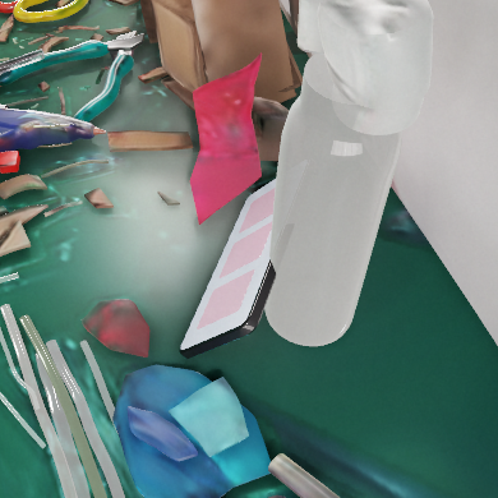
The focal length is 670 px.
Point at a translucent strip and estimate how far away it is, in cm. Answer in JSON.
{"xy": [59, 459], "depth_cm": 40.8}
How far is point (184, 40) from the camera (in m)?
0.576
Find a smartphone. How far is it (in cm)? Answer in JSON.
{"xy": [238, 307], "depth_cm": 42.1}
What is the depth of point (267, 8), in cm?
57.0
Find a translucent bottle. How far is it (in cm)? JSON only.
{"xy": [381, 84], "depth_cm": 29.8}
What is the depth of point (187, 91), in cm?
64.7
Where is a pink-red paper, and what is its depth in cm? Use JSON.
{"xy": [231, 105], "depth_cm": 53.9}
